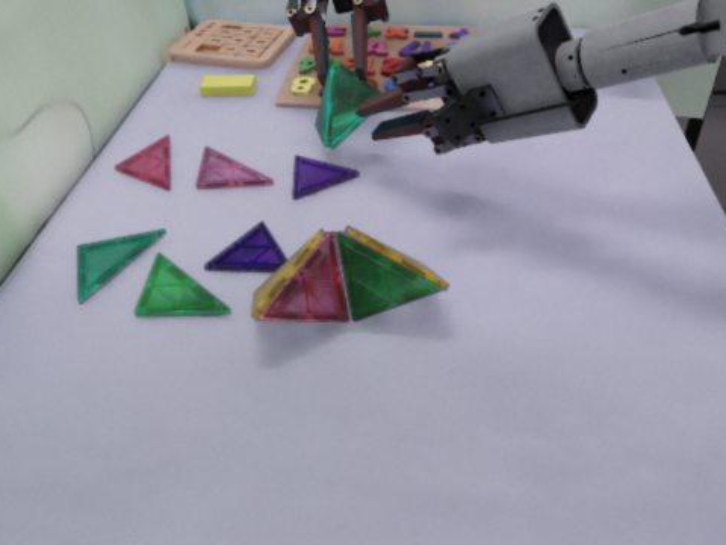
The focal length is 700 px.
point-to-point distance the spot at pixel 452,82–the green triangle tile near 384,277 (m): 0.164
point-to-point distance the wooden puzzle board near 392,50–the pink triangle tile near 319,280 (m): 0.480
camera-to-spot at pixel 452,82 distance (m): 0.539
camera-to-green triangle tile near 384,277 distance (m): 0.505
